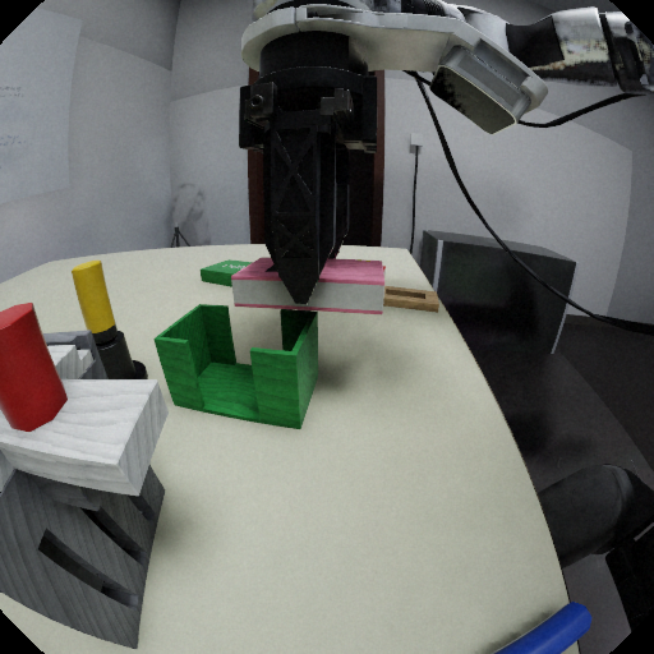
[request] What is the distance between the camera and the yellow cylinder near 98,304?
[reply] About 14.2 centimeters.
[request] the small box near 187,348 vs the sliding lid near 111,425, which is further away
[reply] The small box.
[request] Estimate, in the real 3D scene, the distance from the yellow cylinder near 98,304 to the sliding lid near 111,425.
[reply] About 14.8 centimeters.
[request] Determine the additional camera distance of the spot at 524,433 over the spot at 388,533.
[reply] About 97.0 centimeters.
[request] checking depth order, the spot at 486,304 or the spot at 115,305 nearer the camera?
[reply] The spot at 115,305.
